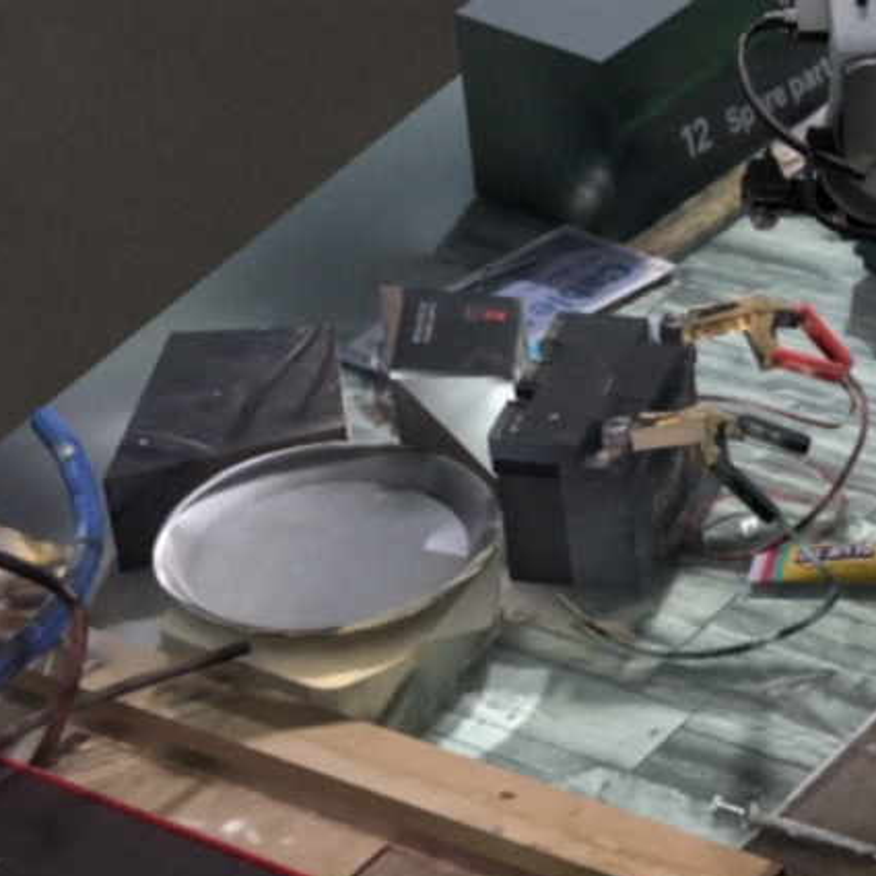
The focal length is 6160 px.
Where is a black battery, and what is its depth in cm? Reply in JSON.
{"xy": [565, 506], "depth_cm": 290.3}
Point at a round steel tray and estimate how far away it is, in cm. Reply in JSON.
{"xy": [384, 553], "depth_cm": 290.0}
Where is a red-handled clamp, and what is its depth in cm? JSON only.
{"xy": [703, 318], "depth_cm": 293.6}
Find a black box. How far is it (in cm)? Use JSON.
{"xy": [200, 427], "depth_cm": 297.6}
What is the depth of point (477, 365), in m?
2.943
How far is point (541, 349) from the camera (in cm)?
295.5
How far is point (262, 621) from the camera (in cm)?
286.6
